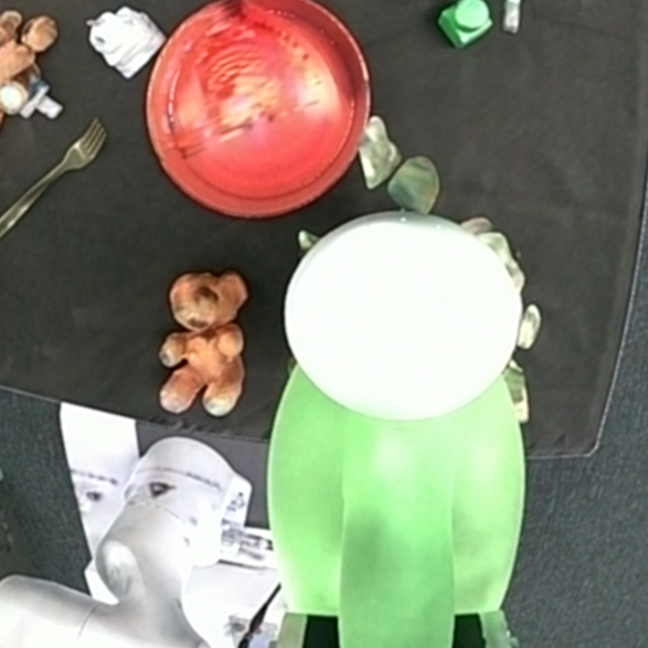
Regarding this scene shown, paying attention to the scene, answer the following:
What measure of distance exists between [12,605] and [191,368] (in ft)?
1.03

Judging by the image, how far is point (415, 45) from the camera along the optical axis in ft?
1.31

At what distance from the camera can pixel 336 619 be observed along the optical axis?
96 mm

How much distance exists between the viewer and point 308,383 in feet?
0.40

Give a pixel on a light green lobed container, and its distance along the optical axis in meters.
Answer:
(397, 317), 0.070 meters

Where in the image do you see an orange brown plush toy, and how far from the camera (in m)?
(212,340), 0.471 m

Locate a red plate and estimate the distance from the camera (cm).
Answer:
[275,145], 43.9 cm

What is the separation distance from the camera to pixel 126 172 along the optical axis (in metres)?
0.47

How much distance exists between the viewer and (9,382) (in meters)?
0.57

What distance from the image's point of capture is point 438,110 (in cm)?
41.6

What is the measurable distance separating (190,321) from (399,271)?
399mm

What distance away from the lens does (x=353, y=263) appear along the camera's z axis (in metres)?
0.07

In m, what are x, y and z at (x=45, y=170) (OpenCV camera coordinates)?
(-0.293, -0.149, 0.473)

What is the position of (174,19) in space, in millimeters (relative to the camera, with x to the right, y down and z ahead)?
(-146, -275, 411)

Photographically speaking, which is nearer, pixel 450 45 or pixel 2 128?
pixel 450 45

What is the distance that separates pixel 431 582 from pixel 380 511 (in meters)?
0.01

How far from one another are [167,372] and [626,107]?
52.5cm

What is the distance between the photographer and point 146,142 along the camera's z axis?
45.3 cm

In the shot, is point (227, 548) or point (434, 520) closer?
point (434, 520)

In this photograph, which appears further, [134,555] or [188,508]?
[188,508]
